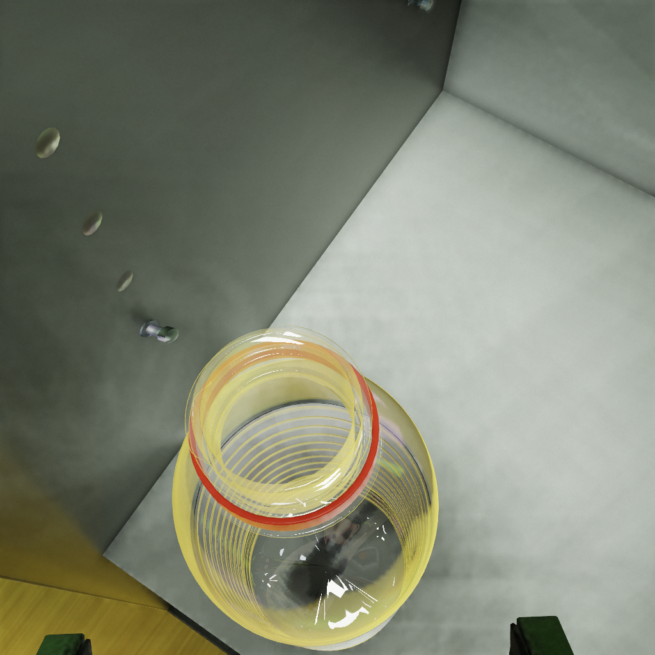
Is the point at (587, 201) further away from the camera than the clear bottle at (286, 425)? Reply YES or NO.
Answer:
YES.
How far from the clear bottle at (286, 425) is the point at (587, 201)? Tell me briefly.
Answer:
Estimated: 9.1 inches.
From the camera's point of view, is the point at (35, 227) more than 4 inches away? Reply YES or NO.
Answer:
YES.
For this image, determine the depth of the point at (13, 586). Answer in a sentence.
Answer:
I'd estimate 24.9 inches.
How far back from the lens is the point at (210, 263)? Tell me briefly.
Answer:
10.2 inches, roughly.
Say which is more distant from the camera: the point at (156, 155) or the point at (477, 460). Tell me briefly.
Answer:
The point at (477, 460).
The point at (499, 238) is how far from the camera? Answer in a sentence.
Answer:
The depth is 14.9 inches.
